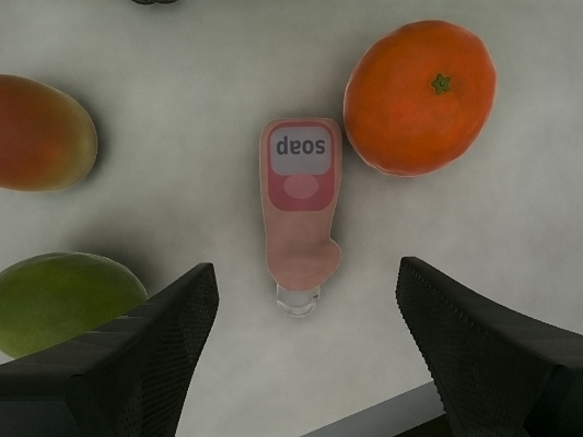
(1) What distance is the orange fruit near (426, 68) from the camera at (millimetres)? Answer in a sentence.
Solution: The orange fruit near (426, 68) lies at roughly 115 mm from the camera.
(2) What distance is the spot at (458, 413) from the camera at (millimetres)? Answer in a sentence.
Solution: The spot at (458, 413) lies at roughly 77 mm from the camera.
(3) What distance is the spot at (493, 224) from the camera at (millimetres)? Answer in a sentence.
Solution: The spot at (493, 224) lies at roughly 181 mm from the camera.
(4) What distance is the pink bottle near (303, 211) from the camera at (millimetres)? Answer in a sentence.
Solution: The pink bottle near (303, 211) lies at roughly 153 mm from the camera.
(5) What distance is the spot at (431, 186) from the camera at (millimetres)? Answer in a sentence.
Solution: The spot at (431, 186) lies at roughly 181 mm from the camera.
